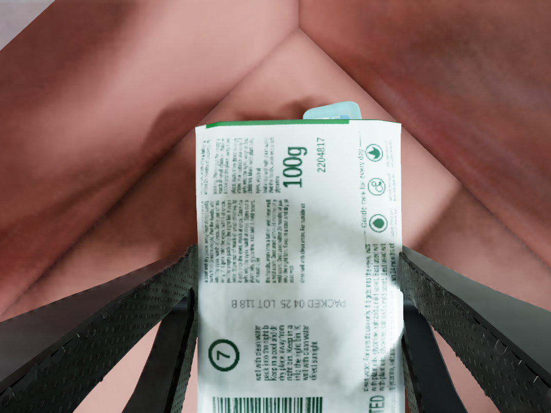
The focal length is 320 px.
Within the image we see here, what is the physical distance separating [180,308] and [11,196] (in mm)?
58

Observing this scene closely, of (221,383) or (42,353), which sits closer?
(42,353)

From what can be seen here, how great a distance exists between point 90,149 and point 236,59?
0.061 m

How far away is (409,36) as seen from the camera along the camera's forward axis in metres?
0.091

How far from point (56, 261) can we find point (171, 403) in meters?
0.101

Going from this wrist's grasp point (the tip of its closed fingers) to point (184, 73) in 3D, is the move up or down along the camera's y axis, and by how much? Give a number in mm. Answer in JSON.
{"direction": "up", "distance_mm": 62}

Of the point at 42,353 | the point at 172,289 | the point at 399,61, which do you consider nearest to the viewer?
the point at 42,353

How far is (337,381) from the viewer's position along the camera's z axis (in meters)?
0.076

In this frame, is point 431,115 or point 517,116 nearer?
point 517,116

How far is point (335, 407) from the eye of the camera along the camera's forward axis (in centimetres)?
7.6

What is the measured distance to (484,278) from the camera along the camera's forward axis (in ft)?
0.416

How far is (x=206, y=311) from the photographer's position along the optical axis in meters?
0.080

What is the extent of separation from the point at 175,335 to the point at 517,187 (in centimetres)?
11.6

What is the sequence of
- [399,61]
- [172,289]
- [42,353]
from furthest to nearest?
[399,61] → [172,289] → [42,353]

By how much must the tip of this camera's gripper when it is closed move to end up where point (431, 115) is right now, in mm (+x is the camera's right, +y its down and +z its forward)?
(51, -51, 19)

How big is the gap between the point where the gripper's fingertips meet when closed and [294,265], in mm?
14

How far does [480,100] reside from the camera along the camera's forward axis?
0.288 ft

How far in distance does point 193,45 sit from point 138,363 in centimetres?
12.3

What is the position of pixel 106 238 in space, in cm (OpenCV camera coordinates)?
(-7.1, 1.4, 13.8)

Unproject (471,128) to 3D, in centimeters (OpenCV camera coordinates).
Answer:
(6.4, -2.5, 10.0)

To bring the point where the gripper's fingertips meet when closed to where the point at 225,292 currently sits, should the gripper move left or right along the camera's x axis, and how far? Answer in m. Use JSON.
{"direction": "left", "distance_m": 0.018}

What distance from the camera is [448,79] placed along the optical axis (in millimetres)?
92

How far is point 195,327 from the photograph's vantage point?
83 millimetres

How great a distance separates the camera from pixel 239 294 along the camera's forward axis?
7.8 centimetres

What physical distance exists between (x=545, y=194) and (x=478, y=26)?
2.34 inches

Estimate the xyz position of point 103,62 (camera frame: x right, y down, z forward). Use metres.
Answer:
(-0.042, -0.035, 0.080)
